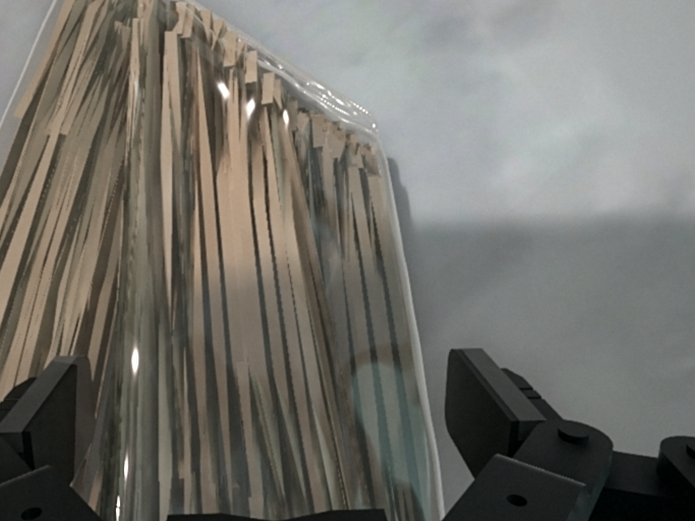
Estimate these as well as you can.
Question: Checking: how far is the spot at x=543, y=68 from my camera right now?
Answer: ~18.6 centimeters.

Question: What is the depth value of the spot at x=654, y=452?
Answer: ~19.6 centimeters.

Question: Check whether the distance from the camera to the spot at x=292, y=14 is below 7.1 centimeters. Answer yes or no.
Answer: No.

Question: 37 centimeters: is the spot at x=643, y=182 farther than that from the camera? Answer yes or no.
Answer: No.

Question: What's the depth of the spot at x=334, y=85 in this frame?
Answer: ~17.7 centimeters.

